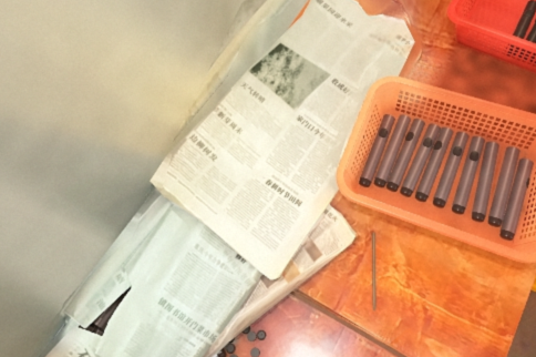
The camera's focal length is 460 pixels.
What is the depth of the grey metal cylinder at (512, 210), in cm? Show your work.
Actual size: about 14.6 cm
Edge pixels: (505, 240), (527, 159)
Size in pixels = sqrt((527 - 505)^2 + (240 - 159)^2) = 84 px
Distance = focal length * actual size / size in pixels = 460 * 14.6 / 84 = 80.0 cm
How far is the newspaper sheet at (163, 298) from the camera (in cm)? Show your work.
Actual size: about 17.9 cm
Edge pixels: (125, 270), (216, 338)
Size in pixels = sqrt((216 - 125)^2 + (338 - 270)^2) = 114 px
Distance = focal length * actual size / size in pixels = 460 * 17.9 / 114 = 72.2 cm
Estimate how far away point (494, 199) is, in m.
0.764
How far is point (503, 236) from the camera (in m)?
0.736
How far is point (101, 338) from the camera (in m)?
0.680
